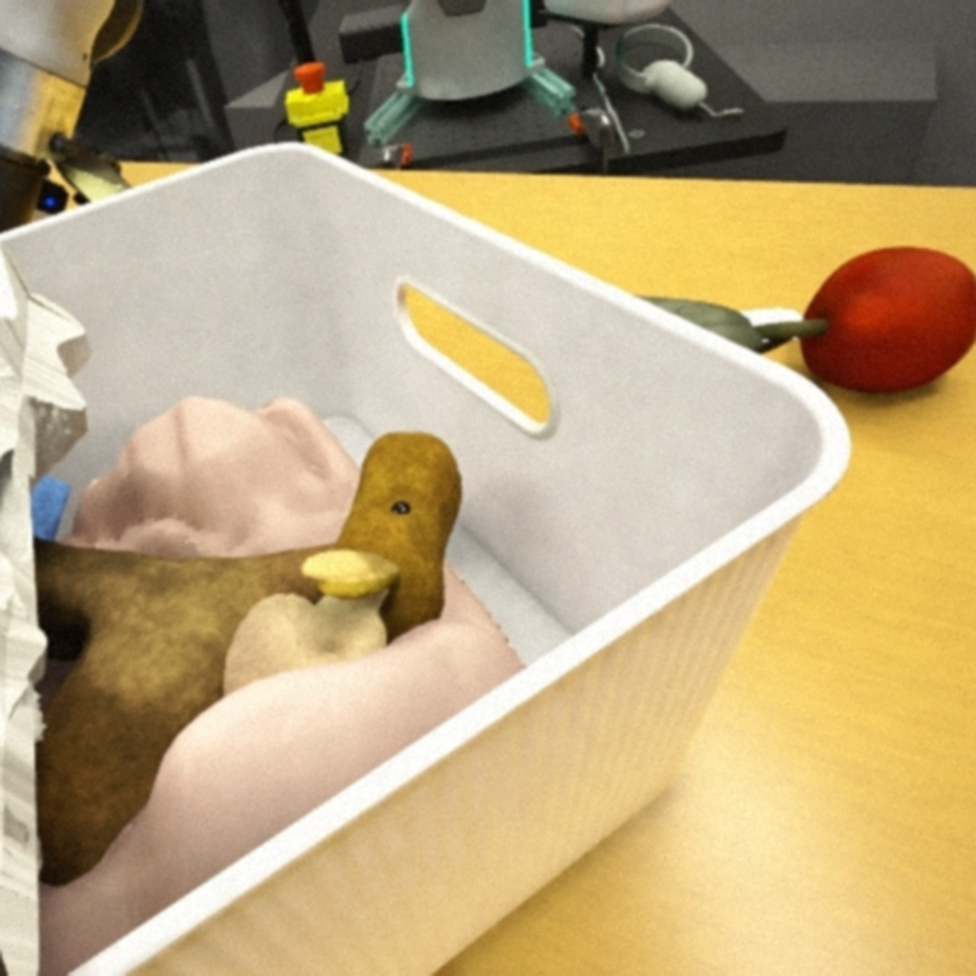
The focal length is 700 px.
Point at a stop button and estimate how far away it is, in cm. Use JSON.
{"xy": [314, 104], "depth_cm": 85.5}
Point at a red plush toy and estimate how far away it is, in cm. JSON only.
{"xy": [893, 348], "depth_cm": 33.3}
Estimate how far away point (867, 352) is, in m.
0.34
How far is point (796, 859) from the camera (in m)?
0.23
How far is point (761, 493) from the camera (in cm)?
17.0
